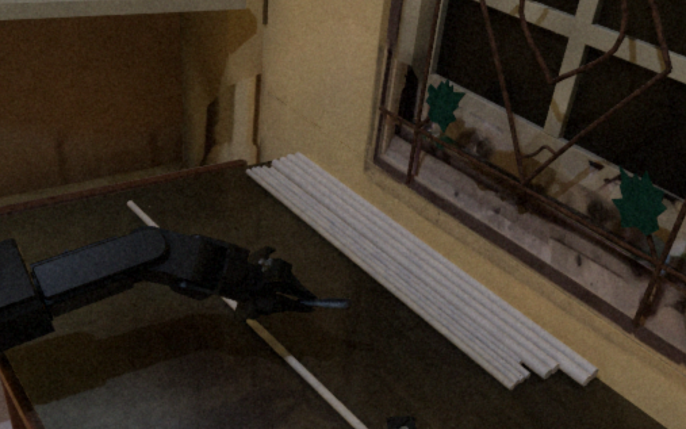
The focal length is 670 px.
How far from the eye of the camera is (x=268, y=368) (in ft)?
3.204

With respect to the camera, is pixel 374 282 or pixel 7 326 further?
pixel 374 282

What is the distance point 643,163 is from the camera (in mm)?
960

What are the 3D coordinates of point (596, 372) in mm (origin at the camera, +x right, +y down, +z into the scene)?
(402, 252, 1015)

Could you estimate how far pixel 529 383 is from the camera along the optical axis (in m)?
0.993

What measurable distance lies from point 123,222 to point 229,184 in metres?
0.244

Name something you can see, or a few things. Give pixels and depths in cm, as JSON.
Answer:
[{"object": "white rod", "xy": [337, 408], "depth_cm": 90.8}, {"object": "thick white tube", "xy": [543, 368], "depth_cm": 99.8}]

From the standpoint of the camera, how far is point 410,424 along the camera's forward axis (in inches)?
21.27

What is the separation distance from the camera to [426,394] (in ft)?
3.138

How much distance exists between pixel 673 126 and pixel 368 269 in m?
0.557

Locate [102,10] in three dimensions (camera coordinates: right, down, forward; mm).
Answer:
(-460, -392, 1358)

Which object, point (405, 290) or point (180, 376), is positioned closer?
point (180, 376)

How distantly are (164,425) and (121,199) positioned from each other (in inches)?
23.25

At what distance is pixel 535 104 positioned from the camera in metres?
1.100

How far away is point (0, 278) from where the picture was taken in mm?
797

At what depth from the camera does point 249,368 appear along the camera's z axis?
974 millimetres

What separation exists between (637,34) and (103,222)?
96.0cm

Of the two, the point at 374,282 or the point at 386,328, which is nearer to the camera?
the point at 386,328
